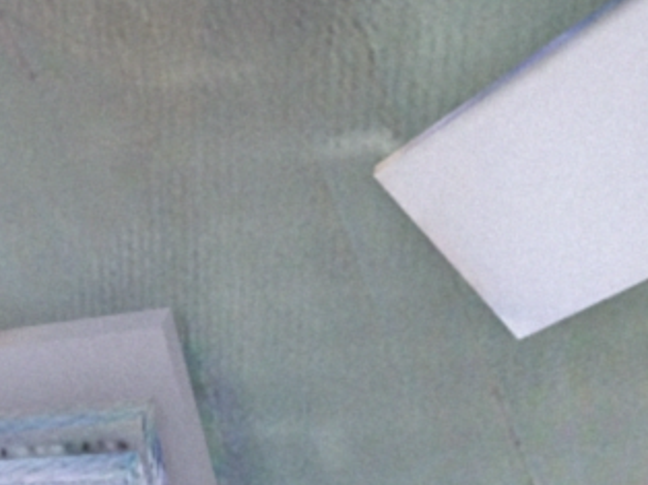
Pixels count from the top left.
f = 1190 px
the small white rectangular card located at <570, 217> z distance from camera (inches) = 5
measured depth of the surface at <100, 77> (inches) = 6
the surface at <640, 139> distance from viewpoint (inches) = 5
